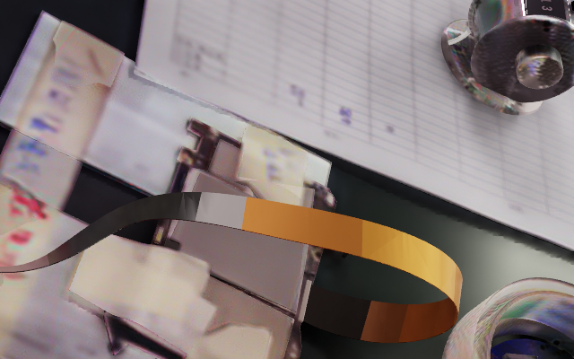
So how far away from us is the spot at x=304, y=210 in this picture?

33.3 cm.

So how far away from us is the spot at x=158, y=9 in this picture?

43.1 cm.

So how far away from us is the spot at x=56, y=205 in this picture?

36.2 cm.

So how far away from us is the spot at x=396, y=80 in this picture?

47.8 cm.

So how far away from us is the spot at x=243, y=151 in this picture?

40.8 cm.

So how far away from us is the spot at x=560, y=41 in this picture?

47.5 cm.

